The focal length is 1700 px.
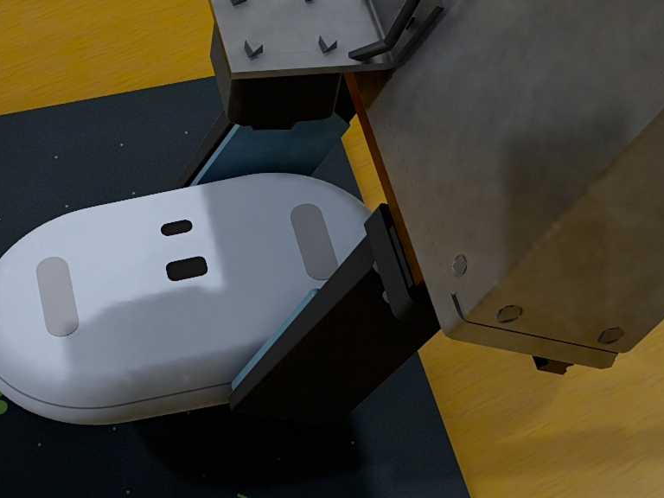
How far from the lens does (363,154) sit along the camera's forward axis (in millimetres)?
515

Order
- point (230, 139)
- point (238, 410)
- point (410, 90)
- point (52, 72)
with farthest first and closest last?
1. point (52, 72)
2. point (230, 139)
3. point (238, 410)
4. point (410, 90)

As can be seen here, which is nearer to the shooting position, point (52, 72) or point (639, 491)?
point (639, 491)

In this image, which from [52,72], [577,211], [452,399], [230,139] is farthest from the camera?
[52,72]

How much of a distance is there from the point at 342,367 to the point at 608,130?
0.12 m

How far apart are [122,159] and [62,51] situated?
0.05 meters

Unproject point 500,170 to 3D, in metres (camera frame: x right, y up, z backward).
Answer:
(0.032, 0.015, -0.323)

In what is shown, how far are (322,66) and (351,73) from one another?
0.094ft

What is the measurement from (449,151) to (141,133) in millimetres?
197

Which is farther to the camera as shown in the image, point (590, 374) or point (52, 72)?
point (52, 72)

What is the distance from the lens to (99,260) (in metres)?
0.42

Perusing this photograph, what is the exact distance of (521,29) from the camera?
326 millimetres

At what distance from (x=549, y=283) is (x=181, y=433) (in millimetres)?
156

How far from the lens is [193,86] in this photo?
1.736ft

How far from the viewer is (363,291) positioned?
1.215ft

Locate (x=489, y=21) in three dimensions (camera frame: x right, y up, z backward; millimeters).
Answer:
(31, 45, -334)

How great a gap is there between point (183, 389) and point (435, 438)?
0.259ft

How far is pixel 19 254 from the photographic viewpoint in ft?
1.37

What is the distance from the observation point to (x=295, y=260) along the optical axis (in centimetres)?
41.5

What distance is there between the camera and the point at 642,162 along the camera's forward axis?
300 millimetres

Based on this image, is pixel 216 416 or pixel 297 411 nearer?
pixel 297 411

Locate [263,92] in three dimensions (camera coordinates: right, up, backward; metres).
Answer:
(-0.014, 0.033, -0.356)

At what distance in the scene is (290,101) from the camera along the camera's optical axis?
0.36m
